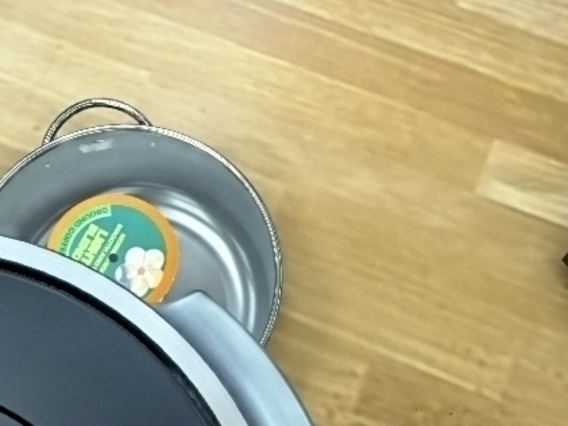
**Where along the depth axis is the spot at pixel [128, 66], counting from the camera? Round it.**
0.53 metres

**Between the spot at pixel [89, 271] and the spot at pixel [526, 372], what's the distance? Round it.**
0.34 metres

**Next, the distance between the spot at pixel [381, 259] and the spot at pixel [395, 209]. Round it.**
0.02 metres

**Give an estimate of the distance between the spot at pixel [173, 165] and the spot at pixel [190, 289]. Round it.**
0.05 metres

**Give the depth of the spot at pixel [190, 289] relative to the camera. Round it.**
0.50 metres

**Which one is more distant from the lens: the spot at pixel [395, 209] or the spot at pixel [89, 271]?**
the spot at pixel [395, 209]

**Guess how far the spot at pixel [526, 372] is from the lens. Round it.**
0.49 metres

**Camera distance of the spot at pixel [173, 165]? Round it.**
0.49 metres

